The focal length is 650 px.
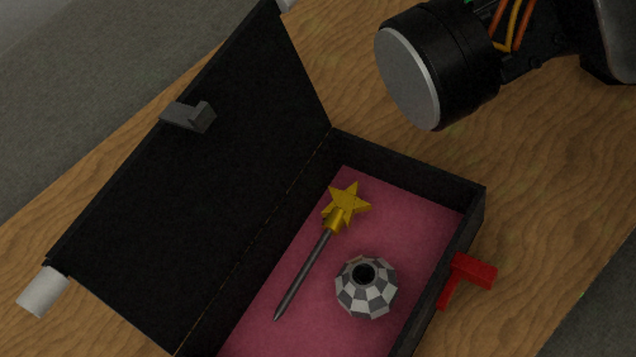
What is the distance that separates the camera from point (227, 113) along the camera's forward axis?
270 millimetres

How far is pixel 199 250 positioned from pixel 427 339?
0.113m

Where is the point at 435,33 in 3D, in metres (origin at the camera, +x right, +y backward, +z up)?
(0.036, -0.197, 0.044)

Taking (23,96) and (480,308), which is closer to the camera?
(480,308)

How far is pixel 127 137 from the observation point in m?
0.398

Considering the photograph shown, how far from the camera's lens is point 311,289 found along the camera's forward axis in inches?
12.61

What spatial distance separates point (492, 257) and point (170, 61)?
0.260 metres

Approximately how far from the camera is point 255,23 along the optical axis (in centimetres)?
26.9

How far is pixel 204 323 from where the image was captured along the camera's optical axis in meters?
0.289

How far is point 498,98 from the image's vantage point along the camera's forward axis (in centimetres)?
36.7

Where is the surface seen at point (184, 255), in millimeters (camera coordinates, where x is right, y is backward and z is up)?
(-56, -271, -32)

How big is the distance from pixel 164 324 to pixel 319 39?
21.7 cm

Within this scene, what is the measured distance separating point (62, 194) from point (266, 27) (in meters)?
0.183

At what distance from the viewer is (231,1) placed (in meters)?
0.476

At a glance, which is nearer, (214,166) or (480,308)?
(214,166)

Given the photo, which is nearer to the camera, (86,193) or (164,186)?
(164,186)

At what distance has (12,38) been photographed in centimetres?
63.3
